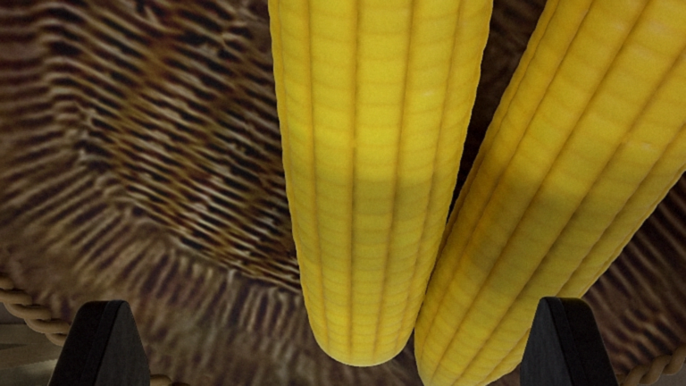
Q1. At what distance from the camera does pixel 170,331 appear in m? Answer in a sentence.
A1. The distance between the lens and pixel 170,331 is 0.252 m.

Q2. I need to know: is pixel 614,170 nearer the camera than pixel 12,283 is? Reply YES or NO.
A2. YES

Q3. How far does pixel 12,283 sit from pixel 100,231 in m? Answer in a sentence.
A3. The straight-line distance between pixel 100,231 and pixel 12,283 is 0.031 m.

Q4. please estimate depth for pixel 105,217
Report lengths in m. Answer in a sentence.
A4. Pixel 105,217 lies at roughly 0.230 m from the camera.

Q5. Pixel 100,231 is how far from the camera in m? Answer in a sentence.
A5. Pixel 100,231 sits 0.230 m from the camera.

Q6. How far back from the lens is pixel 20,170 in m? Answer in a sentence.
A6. The distance between the lens and pixel 20,170 is 0.206 m.

